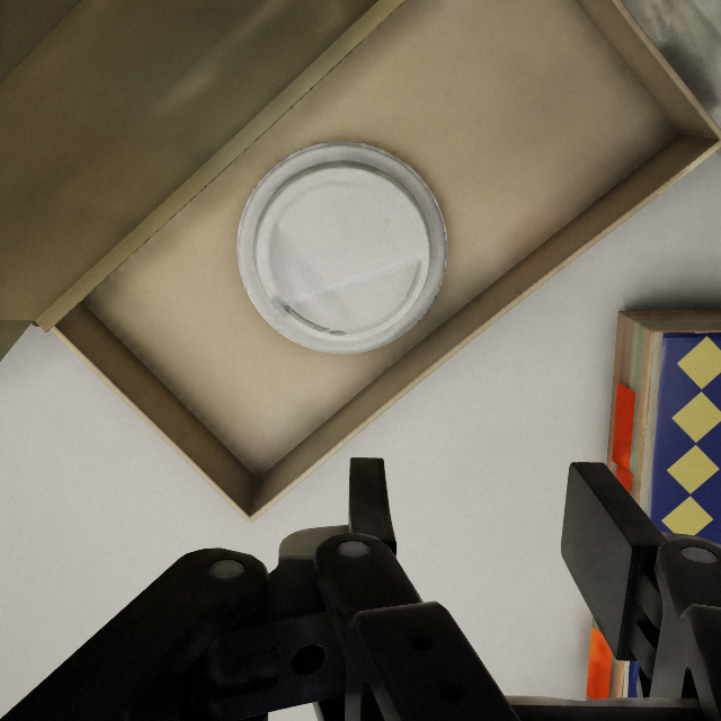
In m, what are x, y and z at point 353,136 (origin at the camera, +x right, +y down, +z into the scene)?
(-0.003, -0.095, 0.347)

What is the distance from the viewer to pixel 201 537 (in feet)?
1.324

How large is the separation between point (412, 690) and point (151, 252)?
303mm

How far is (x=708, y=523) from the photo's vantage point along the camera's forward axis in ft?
1.171

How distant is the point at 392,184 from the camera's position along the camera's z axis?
335mm

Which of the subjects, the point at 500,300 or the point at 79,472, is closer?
the point at 500,300

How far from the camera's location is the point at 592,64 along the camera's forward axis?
0.341 m

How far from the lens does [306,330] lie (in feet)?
1.149

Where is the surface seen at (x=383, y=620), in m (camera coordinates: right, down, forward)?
(0.003, 0.031, 0.096)

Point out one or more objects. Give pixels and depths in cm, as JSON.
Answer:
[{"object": "round lid", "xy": [331, 268], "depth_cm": 34.3}]

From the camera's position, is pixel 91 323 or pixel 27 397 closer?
pixel 91 323

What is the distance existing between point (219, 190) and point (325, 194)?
5.0 cm

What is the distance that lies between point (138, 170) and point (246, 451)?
0.506 feet

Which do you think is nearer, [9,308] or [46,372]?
[9,308]

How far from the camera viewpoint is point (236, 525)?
0.402 metres

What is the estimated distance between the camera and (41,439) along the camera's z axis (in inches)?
15.23

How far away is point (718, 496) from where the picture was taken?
353 millimetres

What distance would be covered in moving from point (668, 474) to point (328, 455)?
0.146 meters
